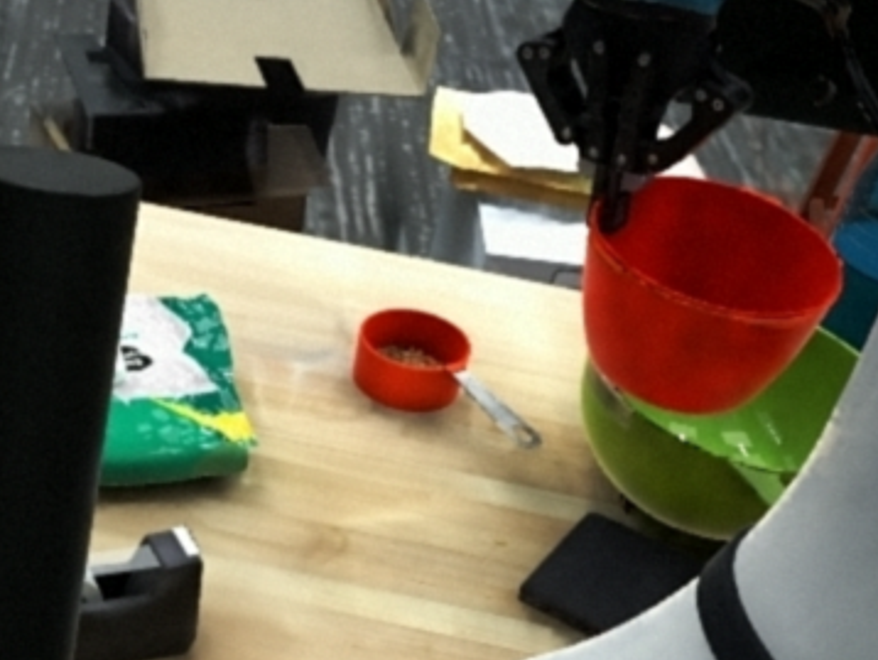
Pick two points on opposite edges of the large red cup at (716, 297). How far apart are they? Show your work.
Actual span ≈ 12.4 cm
Edges: (584, 283), (825, 310)
Span in the image = sqrt((825 - 584)^2 + (310 - 283)^2) = 243 px
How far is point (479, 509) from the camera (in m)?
1.106
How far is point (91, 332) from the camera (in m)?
0.319
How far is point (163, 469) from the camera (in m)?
1.063
